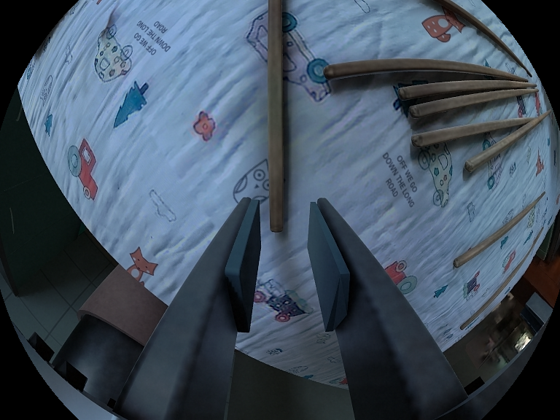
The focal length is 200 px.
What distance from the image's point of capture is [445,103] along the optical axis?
73 millimetres

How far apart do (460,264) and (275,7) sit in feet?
0.706

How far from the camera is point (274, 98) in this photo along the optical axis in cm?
7.7

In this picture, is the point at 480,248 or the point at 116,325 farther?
the point at 116,325

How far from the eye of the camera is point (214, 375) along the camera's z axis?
0.91 inches

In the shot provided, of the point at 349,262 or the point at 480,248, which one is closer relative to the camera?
the point at 349,262

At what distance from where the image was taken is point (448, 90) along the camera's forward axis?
2.77 inches

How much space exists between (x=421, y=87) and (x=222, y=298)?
12.2 centimetres

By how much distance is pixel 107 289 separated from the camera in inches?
6.72

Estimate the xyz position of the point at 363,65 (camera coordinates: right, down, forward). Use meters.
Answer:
(0.038, -0.066, 0.070)

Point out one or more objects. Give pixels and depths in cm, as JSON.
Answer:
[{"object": "wooden chopstick", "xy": [273, 117], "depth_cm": 8.0}]

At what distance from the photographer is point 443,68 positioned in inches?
2.58

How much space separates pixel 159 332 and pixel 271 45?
0.332 ft

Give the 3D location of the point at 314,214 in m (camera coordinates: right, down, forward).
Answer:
(0.012, 0.001, 0.066)

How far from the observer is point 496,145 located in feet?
0.262

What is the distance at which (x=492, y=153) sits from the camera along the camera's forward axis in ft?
0.261

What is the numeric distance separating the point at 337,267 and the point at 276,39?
0.092 meters

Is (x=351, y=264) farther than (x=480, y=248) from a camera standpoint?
No
